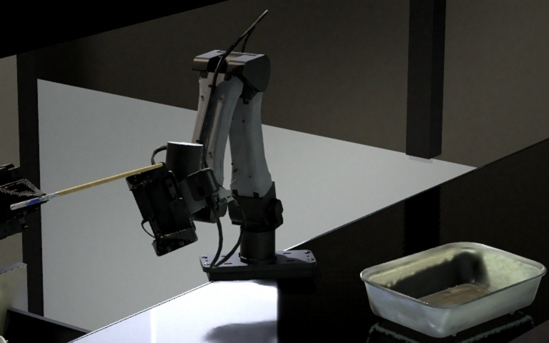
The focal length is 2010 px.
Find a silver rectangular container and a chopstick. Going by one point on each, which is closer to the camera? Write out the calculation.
Silver rectangular container: at (439, 281), depth: about 344.3 cm
Chopstick: at (24, 203), depth: about 287.3 cm
Compare the depths: 287.3 < 344.3
Closer: chopstick
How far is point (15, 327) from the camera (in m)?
3.697
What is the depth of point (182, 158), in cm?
315.5
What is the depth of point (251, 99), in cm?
335.1
